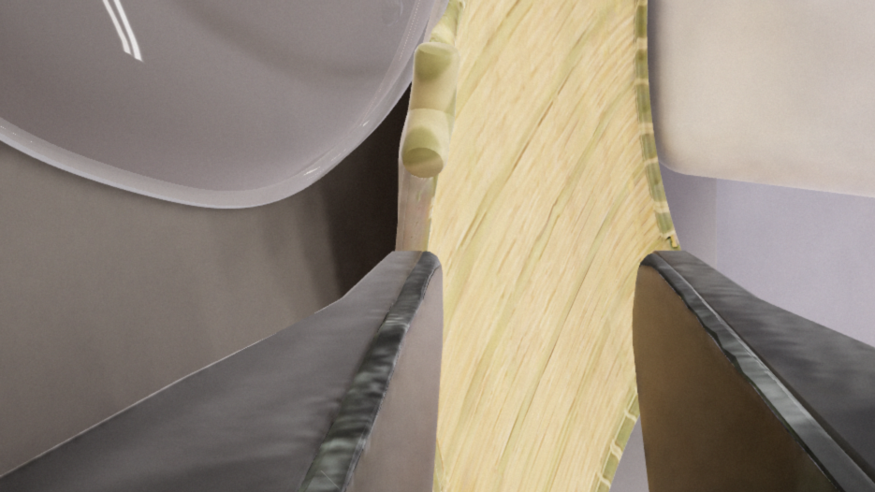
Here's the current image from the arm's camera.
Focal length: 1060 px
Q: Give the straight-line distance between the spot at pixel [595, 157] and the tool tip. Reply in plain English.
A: Right now, the spot at pixel [595, 157] is 229mm from the gripper tips.
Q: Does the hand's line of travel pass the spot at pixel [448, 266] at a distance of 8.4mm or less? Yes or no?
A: no
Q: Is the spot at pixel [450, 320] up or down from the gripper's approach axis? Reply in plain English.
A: For pointing at the spot at pixel [450, 320], the required vertical shift in the tool frame is down.
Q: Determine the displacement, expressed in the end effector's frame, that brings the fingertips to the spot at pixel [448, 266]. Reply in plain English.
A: The TCP reaches the spot at pixel [448, 266] after a tool-frame translation of 13mm to the left, 13mm down and 109mm forward.
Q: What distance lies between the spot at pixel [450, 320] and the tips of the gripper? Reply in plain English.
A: Measured at the fingertips, my distance to the spot at pixel [450, 320] is 113mm.
